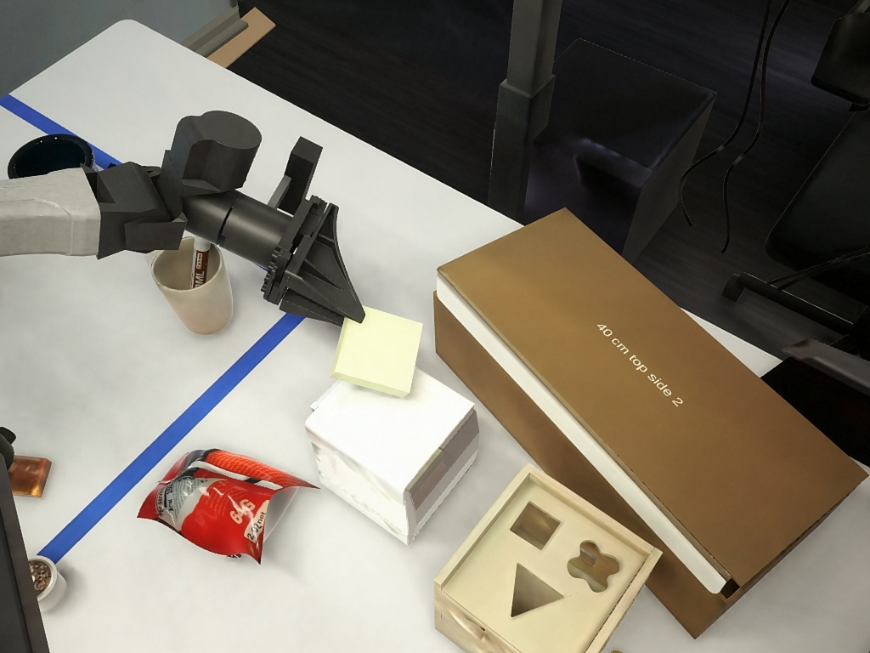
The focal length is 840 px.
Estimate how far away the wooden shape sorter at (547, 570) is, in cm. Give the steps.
Physical span ≈ 13.0 cm
Opposite edges: (501, 638), (584, 517)
Span in pixels = √((584 - 501)² + (638 - 517)²) = 147 px
Distance from the camera = focal length · physical span / span in pixels = 840 · 13.0 / 147 = 74.3 cm
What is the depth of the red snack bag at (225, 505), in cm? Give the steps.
Physical span ≈ 9.9 cm
Opposite edges: (205, 549), (249, 456)
Span in pixels = √((249 - 205)² + (549 - 456)²) = 103 px
Distance from the camera = focal length · physical span / span in pixels = 840 · 9.9 / 103 = 80.7 cm
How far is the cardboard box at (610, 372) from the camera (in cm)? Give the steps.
Physical span ≈ 41.7 cm
Opposite edges: (491, 242), (782, 558)
Span in pixels = √((782 - 491)² + (558 - 242)²) = 430 px
Distance from the camera = focal length · physical span / span in pixels = 840 · 41.7 / 430 = 81.5 cm
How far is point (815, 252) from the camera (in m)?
1.353
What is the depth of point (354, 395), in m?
0.804
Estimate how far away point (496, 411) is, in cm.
93.3
